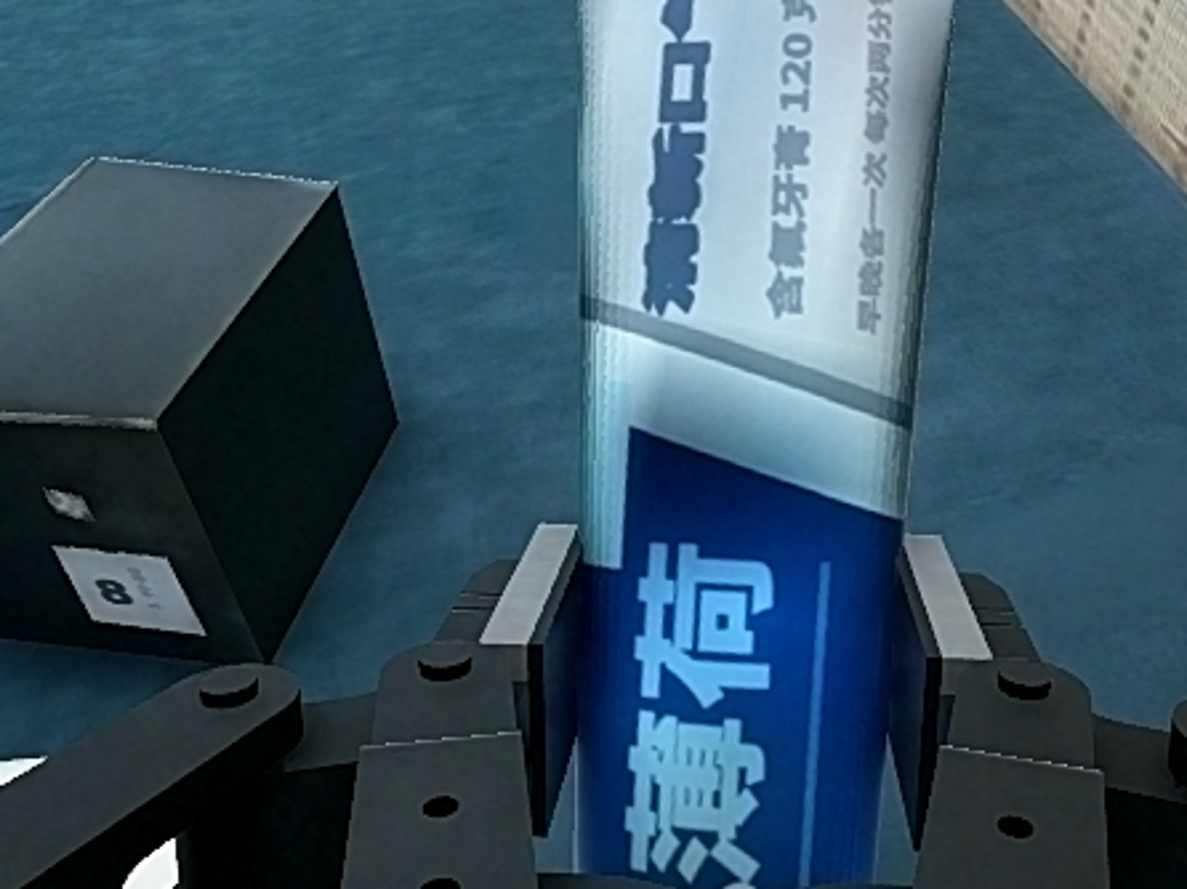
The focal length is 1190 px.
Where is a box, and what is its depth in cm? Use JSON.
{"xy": [174, 491], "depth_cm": 29.4}
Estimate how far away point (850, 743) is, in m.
0.137
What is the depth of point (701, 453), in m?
0.138
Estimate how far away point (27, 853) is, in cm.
8.5
